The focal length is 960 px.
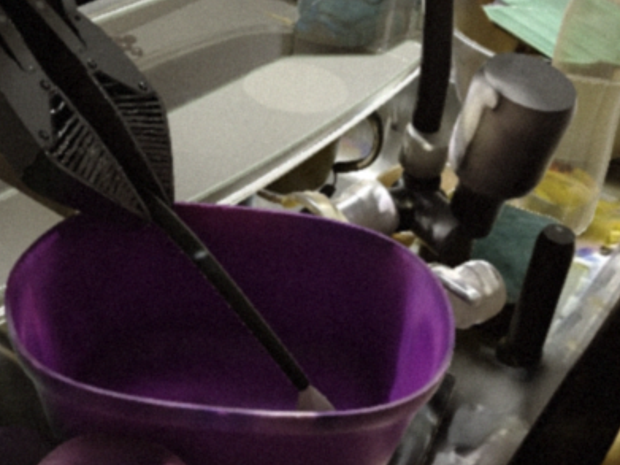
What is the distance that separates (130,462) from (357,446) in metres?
0.090

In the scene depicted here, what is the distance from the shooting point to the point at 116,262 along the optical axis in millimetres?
470

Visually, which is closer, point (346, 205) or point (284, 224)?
point (284, 224)

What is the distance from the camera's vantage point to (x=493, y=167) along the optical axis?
488 millimetres

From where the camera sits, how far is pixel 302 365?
494 millimetres

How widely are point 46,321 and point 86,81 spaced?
0.356 feet

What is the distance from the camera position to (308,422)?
0.363m

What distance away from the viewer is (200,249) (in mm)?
427

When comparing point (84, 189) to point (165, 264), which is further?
point (165, 264)

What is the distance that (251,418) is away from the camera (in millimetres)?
362

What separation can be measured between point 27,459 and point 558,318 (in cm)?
34.8

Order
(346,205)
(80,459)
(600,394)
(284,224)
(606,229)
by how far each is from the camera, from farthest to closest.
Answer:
1. (600,394)
2. (606,229)
3. (346,205)
4. (284,224)
5. (80,459)

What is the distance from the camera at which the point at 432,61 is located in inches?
20.26

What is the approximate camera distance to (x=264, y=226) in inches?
18.54

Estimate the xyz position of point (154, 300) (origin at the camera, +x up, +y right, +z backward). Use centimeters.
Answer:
(-3.5, -7.8, -48.8)

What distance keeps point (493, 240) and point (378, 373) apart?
0.184 metres

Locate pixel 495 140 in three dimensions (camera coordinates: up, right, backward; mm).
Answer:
(46, 94, -479)
